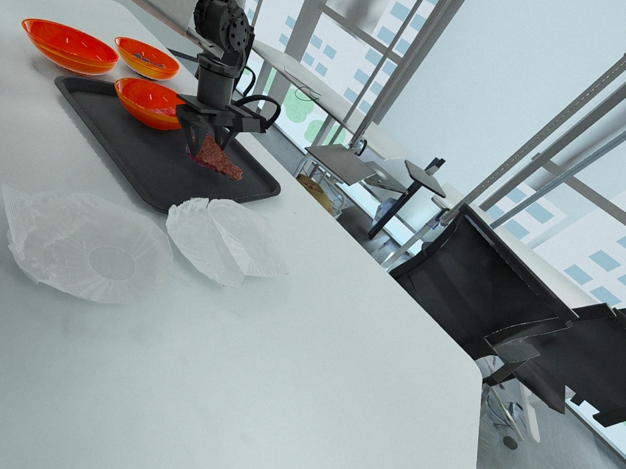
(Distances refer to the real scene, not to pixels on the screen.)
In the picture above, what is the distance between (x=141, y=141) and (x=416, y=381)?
0.706 meters

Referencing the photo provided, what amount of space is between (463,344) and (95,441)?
1.191 metres

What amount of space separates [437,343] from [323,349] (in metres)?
0.306

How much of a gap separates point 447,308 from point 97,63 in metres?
1.383

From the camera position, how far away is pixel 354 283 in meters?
0.551

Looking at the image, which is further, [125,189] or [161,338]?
[125,189]

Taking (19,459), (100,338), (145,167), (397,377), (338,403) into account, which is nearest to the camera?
(19,459)

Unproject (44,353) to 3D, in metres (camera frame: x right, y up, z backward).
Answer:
(-0.259, -0.115, -0.241)

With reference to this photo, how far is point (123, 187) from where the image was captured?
16.45 inches

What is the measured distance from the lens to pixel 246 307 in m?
0.381

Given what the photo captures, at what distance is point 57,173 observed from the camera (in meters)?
0.376

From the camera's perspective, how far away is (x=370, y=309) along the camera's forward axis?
0.519m

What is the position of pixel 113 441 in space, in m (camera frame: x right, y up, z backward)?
(-0.180, -0.187, -0.225)

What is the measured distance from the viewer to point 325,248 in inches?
23.02

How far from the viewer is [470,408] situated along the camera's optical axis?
470mm

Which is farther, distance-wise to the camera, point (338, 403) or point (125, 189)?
point (125, 189)

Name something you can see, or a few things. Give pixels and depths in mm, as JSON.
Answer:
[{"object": "translucent white shell", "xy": [211, 259], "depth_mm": 355}, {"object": "meat slab", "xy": [217, 159], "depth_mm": 508}]

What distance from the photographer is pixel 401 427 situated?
0.373 m
